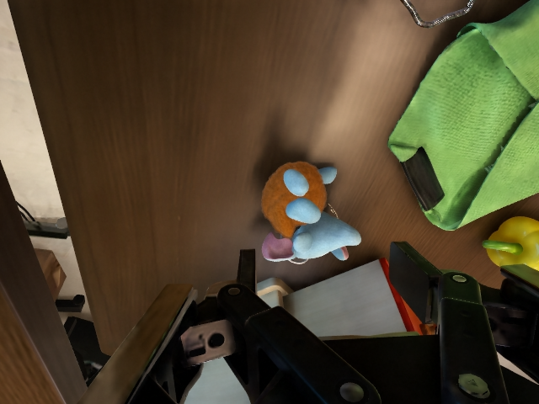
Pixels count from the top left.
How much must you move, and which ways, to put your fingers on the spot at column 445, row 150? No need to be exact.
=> To get to the spot at column 445, row 150: 4 in right, 2 in up and 2 in forward.
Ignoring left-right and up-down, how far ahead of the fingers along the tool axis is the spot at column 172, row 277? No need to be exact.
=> That'd be 5 in.
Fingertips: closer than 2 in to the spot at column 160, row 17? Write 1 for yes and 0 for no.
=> 0
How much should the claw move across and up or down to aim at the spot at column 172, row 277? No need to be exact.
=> Approximately 4 in left and 3 in down.
